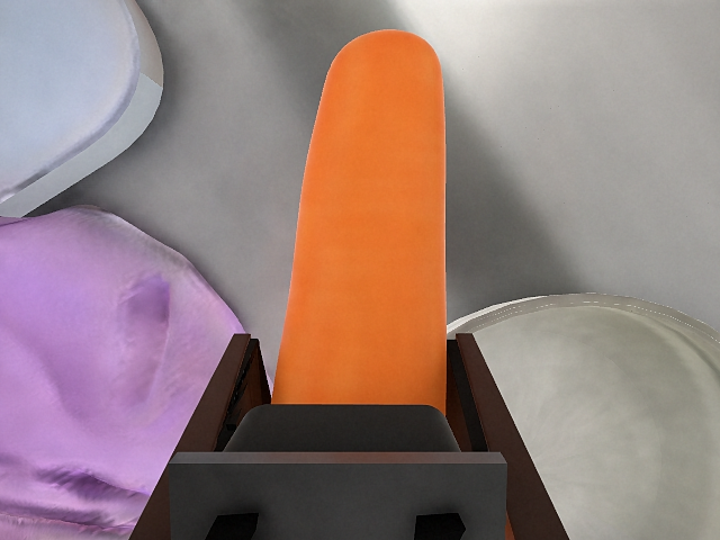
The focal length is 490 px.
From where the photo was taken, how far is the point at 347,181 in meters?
0.110

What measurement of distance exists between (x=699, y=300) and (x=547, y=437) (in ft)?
0.326

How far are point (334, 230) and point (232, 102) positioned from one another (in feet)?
0.490

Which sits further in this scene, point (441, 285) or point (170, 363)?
point (170, 363)

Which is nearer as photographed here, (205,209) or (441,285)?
(441,285)

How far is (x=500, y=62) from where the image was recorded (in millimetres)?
228

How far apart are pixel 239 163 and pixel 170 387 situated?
107mm

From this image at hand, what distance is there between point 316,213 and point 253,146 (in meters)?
0.133

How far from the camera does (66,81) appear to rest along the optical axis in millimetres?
205

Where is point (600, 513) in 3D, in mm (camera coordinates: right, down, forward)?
(119, 121, 242)

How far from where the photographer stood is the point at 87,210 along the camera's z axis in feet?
0.732

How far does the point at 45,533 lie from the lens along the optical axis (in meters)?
0.214

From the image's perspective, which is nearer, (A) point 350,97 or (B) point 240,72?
(A) point 350,97

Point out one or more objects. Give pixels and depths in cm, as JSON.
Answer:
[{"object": "orange carrot", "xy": [376, 312], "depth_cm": 10.7}]

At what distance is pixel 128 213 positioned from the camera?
234mm

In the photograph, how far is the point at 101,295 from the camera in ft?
0.665

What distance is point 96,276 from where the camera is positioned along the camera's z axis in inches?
8.02

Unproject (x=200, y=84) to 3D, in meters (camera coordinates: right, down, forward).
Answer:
(-0.075, -0.087, 0.229)
